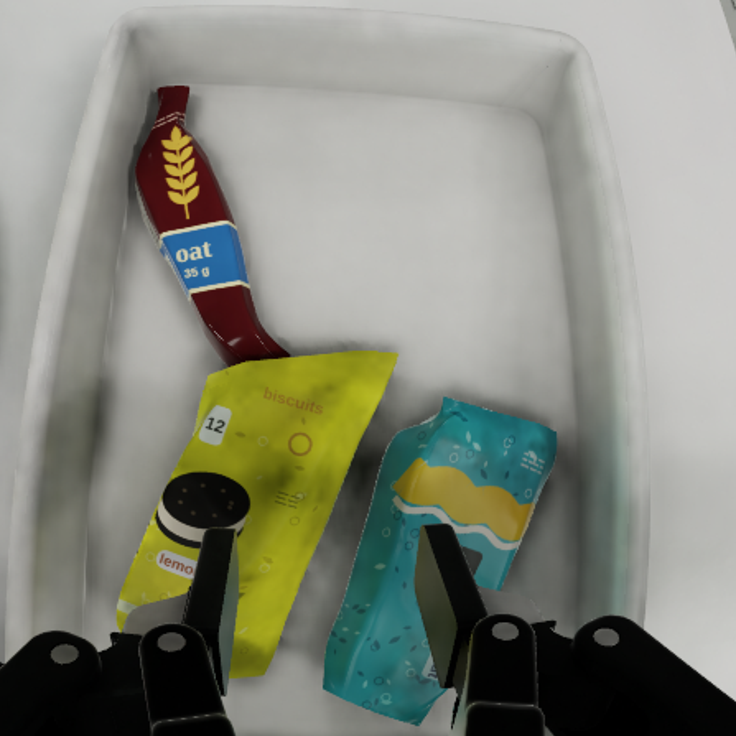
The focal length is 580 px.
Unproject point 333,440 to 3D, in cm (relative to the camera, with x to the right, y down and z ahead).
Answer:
(-1.1, 2.4, 19.1)

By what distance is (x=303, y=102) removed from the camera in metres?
0.23

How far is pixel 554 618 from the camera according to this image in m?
0.21

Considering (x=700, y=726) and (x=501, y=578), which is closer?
(x=700, y=726)

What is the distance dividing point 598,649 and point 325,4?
0.28 meters

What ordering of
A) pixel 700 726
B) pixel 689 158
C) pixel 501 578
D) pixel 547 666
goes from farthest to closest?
pixel 689 158 → pixel 501 578 → pixel 547 666 → pixel 700 726

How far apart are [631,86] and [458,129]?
0.365 feet

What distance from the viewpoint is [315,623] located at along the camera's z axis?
0.20 m

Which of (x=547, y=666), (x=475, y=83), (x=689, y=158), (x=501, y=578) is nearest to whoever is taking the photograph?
(x=547, y=666)

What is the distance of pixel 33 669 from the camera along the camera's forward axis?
0.257ft

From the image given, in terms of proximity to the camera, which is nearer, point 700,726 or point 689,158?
point 700,726

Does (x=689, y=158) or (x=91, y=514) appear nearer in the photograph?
(x=91, y=514)

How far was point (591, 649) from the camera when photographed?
0.304ft

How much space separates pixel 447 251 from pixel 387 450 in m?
0.08

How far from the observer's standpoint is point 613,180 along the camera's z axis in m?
0.19

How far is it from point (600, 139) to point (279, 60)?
0.13 meters

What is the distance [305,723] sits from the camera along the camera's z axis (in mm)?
195

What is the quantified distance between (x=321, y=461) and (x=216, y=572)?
0.247 feet

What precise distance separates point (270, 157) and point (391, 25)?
0.07m

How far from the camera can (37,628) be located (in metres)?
0.15

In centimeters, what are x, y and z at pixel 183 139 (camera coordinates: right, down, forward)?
(-7.1, -8.7, 20.4)

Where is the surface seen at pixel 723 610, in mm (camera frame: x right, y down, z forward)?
(166, 118, 225)

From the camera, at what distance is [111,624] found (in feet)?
0.63
